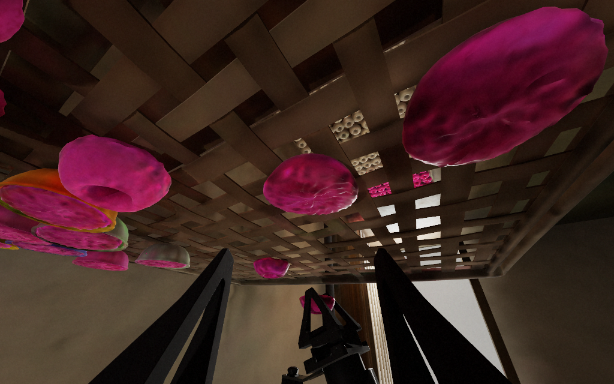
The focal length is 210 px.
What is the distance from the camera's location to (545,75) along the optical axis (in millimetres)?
67

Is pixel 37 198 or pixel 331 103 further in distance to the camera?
pixel 37 198

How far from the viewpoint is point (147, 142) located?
12.9 centimetres

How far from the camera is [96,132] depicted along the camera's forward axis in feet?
0.41

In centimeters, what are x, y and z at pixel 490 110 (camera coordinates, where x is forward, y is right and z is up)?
(7.7, 6.7, 3.0)

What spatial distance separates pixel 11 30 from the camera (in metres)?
0.07

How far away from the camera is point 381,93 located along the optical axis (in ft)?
0.32

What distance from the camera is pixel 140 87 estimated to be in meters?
0.10

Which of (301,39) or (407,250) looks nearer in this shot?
(301,39)

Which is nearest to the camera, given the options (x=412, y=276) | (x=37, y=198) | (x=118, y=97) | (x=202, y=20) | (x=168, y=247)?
(x=202, y=20)

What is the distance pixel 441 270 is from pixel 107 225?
0.46 m

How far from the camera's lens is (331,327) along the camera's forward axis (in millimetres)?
284

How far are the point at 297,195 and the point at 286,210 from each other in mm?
24

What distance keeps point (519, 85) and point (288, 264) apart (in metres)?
0.34

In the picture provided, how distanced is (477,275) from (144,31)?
486 mm

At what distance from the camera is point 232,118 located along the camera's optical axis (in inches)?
4.45

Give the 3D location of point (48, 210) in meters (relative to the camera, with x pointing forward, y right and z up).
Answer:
(0.148, -0.182, -0.013)
